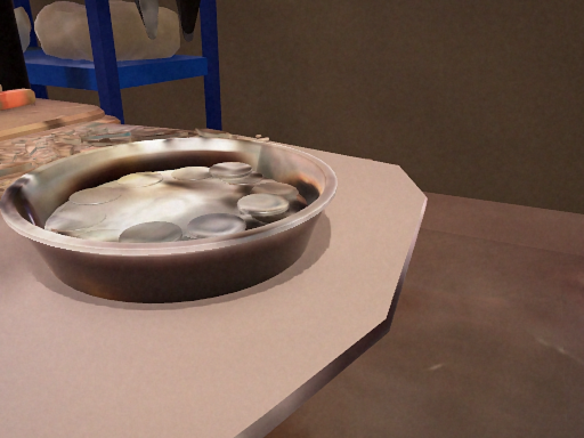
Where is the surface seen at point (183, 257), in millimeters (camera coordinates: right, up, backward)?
(-38, -13, -162)

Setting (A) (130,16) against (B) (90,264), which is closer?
(B) (90,264)

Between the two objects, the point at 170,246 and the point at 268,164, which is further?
the point at 268,164

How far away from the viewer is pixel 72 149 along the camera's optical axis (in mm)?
366

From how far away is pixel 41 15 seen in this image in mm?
1370

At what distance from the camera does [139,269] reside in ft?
0.538

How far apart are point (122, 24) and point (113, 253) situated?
4.554 feet

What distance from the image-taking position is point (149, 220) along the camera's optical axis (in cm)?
20.9

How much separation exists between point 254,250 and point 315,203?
3.5 cm

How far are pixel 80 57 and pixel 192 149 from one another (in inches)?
52.39

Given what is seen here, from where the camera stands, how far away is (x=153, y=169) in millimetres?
279

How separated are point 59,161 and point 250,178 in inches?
3.90

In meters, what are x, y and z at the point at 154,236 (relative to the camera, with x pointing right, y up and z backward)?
(-0.055, -0.007, -0.187)

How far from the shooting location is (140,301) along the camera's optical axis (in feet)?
0.580

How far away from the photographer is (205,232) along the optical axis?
0.192 m

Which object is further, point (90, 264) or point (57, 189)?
point (57, 189)

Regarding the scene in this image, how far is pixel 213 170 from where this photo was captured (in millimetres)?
265
